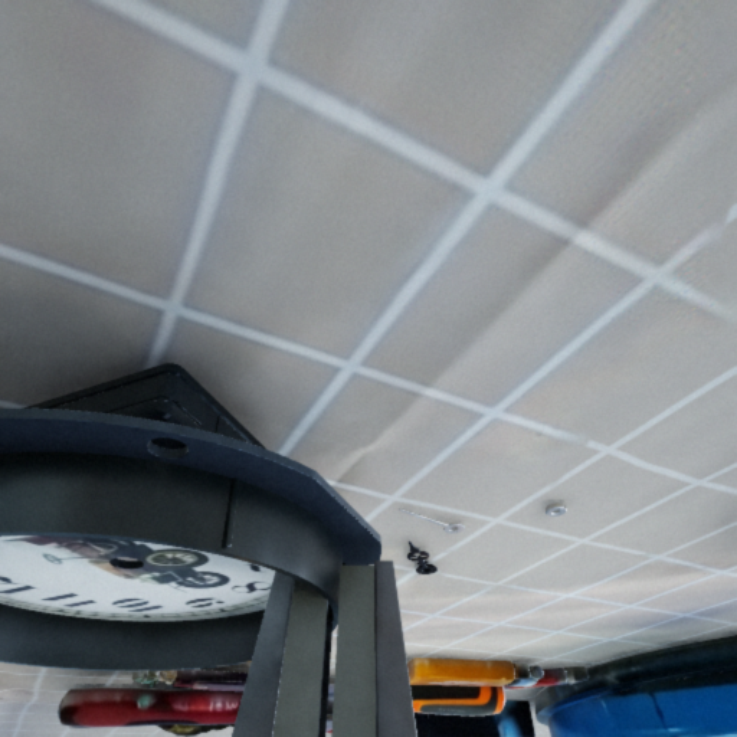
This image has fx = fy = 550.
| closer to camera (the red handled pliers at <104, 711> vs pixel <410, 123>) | pixel <410, 123> |
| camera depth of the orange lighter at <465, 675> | 0.352 metres |
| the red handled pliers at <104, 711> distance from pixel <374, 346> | 0.345 metres |
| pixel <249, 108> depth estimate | 0.085 metres |
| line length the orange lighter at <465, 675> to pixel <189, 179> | 0.357 metres |
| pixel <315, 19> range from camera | 0.076 metres |
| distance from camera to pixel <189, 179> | 0.094 metres |
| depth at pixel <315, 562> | 0.112 metres |
